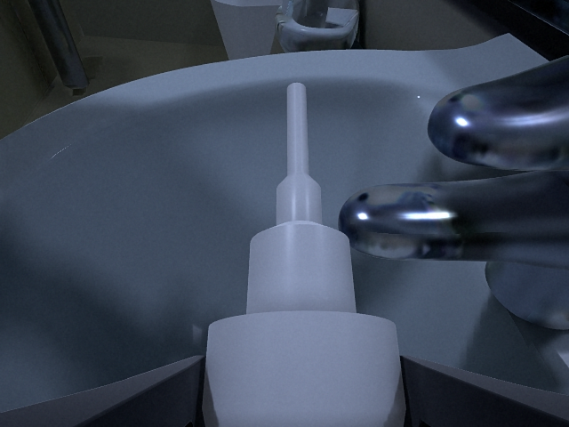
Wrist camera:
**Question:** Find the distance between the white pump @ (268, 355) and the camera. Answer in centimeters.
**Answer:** 6.7 cm

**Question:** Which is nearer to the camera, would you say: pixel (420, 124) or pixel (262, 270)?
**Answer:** Pixel (262, 270)

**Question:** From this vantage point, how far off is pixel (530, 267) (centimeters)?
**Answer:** 17.3 cm

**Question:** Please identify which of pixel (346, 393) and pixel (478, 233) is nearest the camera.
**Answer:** Pixel (346, 393)

